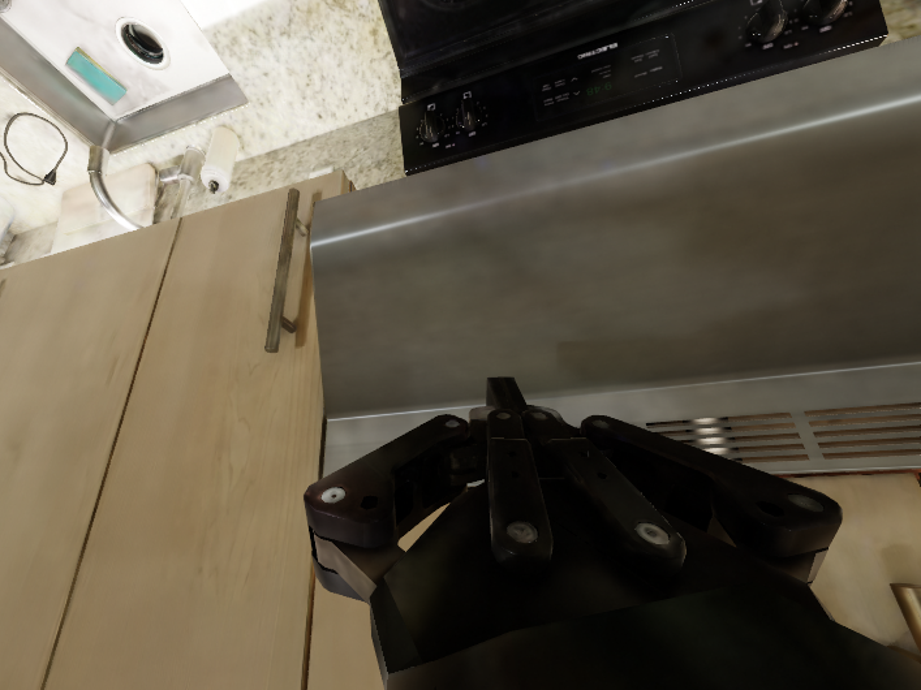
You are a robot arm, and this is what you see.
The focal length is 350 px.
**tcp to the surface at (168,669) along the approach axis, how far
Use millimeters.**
15 mm

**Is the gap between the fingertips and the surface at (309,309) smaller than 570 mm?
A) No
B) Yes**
B)

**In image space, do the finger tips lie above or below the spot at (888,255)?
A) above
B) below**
B)

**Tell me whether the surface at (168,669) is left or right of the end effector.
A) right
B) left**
B)

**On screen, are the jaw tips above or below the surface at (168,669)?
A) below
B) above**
B)

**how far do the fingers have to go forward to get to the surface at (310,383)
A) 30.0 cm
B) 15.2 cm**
B)

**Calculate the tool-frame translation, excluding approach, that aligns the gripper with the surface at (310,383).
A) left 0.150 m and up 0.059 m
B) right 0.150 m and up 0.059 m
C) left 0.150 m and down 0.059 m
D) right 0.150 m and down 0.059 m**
C)

